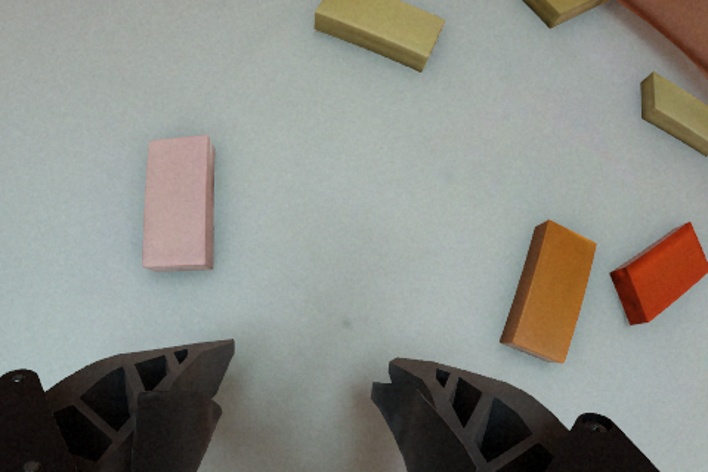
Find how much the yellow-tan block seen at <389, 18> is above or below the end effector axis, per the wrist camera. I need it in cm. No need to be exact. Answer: up: 13
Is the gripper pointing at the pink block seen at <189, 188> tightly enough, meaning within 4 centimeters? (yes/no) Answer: no
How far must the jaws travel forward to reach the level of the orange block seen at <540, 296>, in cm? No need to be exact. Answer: 5
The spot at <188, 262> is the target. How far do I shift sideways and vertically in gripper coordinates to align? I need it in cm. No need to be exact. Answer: left: 5, up: 2
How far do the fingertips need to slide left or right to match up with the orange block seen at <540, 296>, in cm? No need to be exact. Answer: right: 9
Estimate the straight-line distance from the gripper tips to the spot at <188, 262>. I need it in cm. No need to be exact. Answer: 7
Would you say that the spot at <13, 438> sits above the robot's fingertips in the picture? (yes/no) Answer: no
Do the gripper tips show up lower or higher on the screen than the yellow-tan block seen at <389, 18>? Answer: lower
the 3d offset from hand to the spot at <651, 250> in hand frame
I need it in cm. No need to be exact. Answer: right: 16, up: 2, forward: 6
